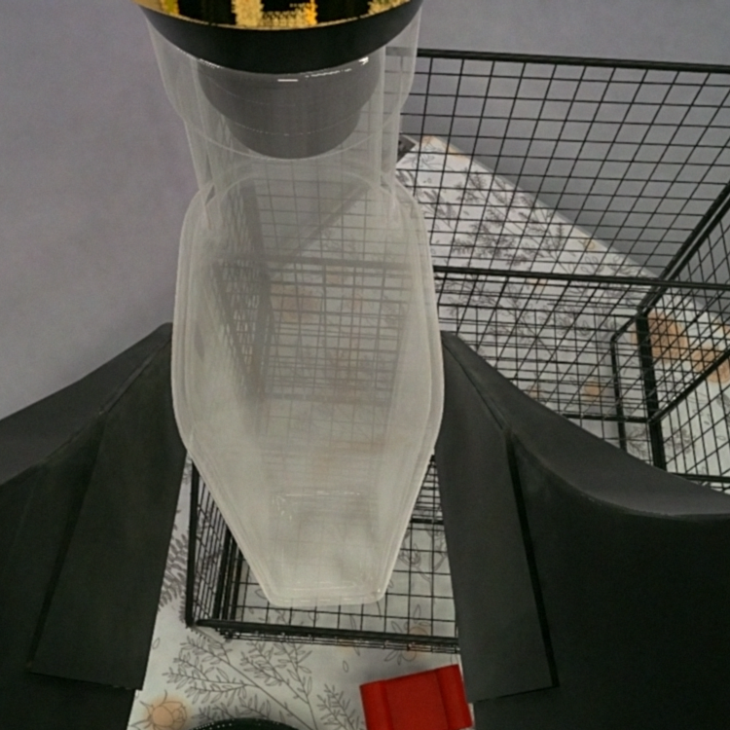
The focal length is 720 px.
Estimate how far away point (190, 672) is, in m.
0.414
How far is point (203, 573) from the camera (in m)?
0.438
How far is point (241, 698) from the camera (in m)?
0.409
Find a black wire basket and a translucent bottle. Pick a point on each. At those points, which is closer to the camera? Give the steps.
Black wire basket: at (654, 413), depth ≈ 44.1 cm
Translucent bottle: at (349, 292), depth ≈ 9.6 cm
Compare the depths: 9.6 < 44.1
Answer: translucent bottle
